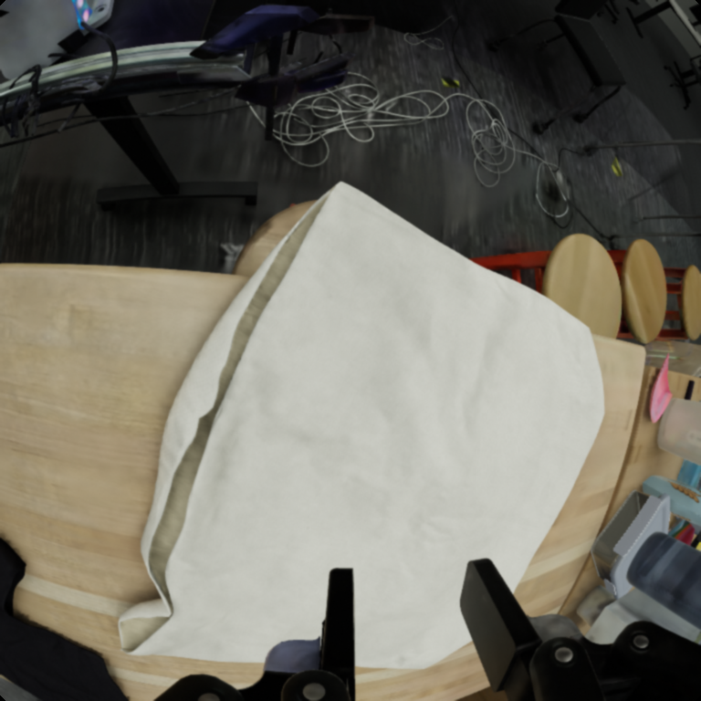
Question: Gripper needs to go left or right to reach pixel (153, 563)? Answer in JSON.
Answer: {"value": "left"}

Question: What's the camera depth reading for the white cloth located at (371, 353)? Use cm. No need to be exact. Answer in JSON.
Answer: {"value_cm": 20}

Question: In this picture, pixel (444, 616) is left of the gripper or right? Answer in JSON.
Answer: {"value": "right"}

